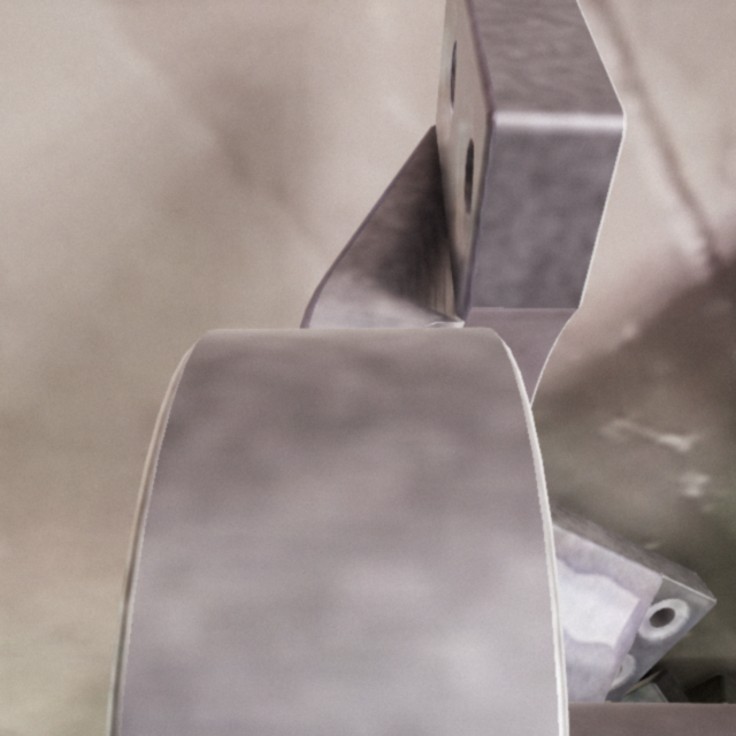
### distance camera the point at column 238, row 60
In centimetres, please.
19.5 centimetres

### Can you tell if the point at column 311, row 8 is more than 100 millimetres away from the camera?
yes

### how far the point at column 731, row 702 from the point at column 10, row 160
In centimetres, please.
39.8 centimetres

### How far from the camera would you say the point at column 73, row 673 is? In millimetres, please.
405 millimetres

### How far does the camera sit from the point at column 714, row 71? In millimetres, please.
202 millimetres

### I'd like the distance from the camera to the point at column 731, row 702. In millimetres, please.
419 millimetres

